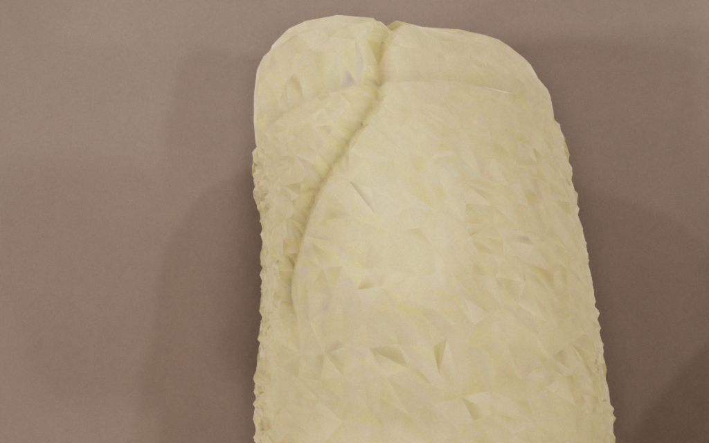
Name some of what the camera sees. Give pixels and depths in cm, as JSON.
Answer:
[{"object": "yellow rolled towel", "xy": [420, 137], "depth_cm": 17.0}]

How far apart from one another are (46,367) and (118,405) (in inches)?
0.95

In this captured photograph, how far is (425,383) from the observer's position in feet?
0.515

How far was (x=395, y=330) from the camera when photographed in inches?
6.33

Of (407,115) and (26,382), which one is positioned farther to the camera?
(26,382)

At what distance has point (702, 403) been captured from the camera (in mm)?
232

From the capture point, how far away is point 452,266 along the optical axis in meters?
0.161

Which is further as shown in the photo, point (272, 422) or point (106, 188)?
point (106, 188)

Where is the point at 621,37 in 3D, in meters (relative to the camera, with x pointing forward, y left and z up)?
(0.267, -0.085, 0.059)

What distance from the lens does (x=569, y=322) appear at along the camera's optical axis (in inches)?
6.71

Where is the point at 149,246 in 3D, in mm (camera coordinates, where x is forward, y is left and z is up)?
(250, 61, -7)

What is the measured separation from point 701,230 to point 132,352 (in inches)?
6.68

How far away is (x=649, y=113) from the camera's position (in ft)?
0.849

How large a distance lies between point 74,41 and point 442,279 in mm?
169

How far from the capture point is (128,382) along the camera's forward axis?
238 mm

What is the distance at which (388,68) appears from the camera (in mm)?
179

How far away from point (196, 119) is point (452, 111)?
0.113 m

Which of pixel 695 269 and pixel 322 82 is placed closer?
pixel 322 82
